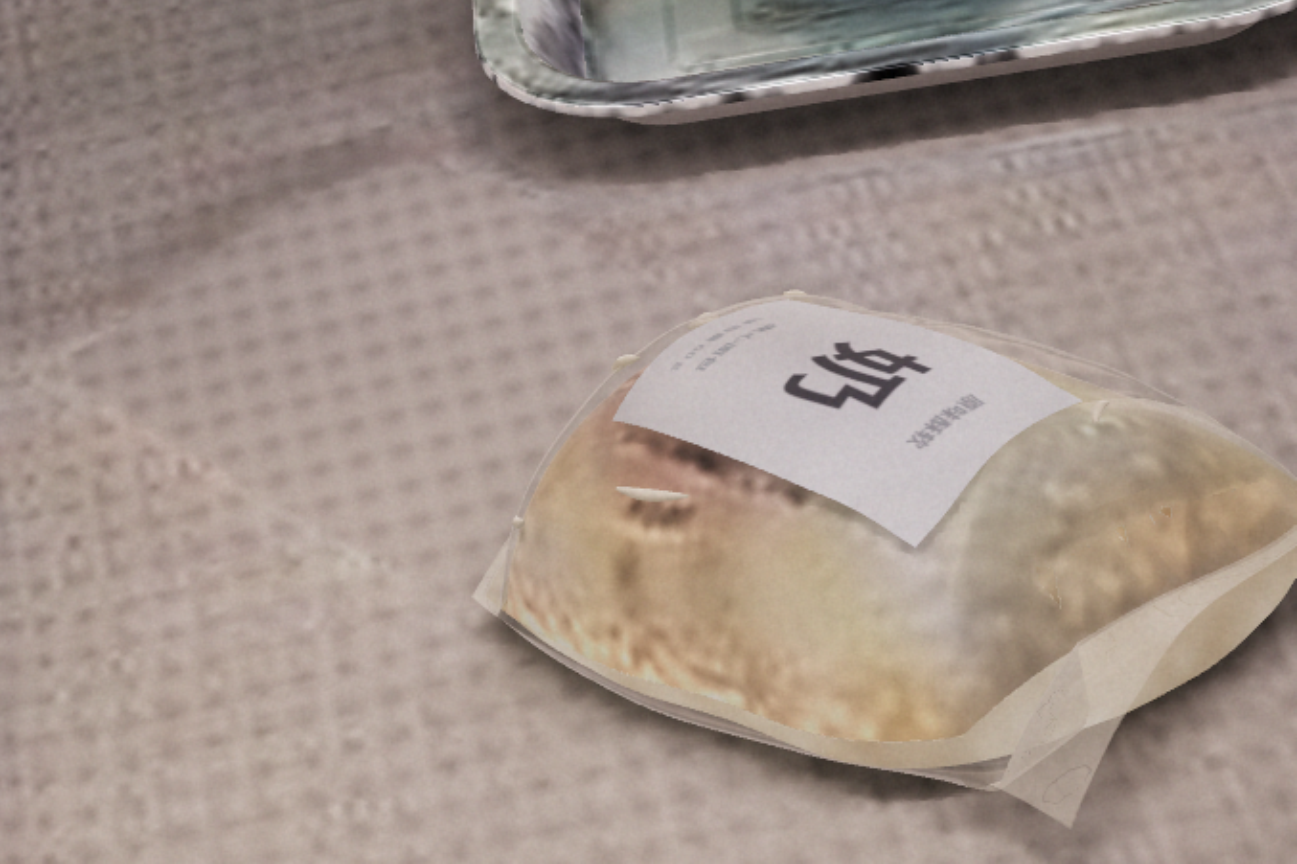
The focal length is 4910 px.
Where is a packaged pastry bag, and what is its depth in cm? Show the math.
Location: (910, 575)
Edges: (551, 445), (1245, 638)
Size in the image = sqrt((1245 - 551)^2 + (638 - 445)^2) = 720 px
Physical size ≈ 12.5 cm
Depth = focal length * physical size / size in the image = 4910 * 12.5 / 720 = 85.2 cm
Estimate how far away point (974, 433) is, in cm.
82.8
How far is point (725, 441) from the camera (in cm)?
84.2
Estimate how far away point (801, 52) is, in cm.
102.1
